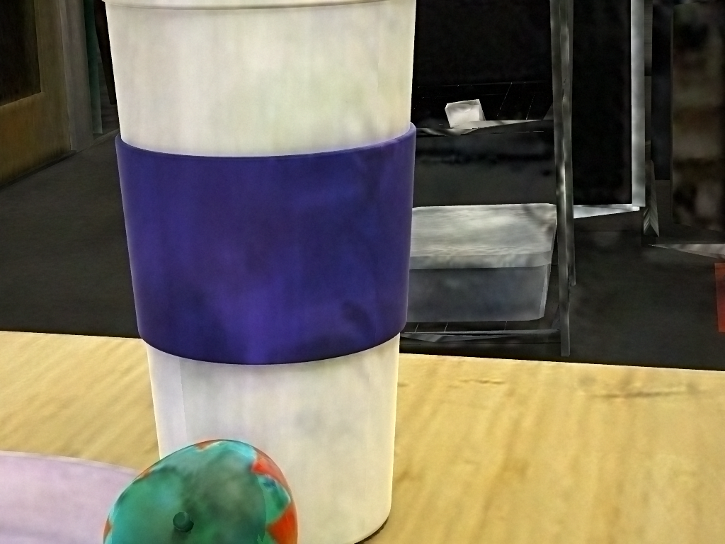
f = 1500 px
camera depth of the spot at [175, 449]: 0.427 metres.
the spot at [431, 397] camera distance: 0.557 metres.
shallower of the spot at [42, 377] and the spot at [707, 519]: The spot at [707, 519].
Euclidean the spot at [233, 190]–the spot at [175, 449]: 0.084 metres.
measured depth of the spot at [233, 190]: 0.388 metres.
distance camera to the spot at [323, 362]: 0.408 metres.
